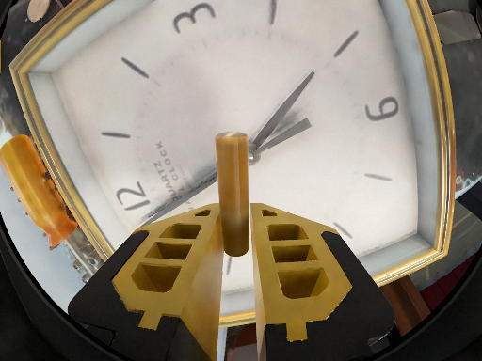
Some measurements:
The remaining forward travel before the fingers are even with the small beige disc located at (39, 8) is 10.3 cm.
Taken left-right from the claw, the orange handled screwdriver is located 14.7 cm to the left.
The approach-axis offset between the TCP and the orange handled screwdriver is 2.6 cm.
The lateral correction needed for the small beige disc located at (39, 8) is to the left.
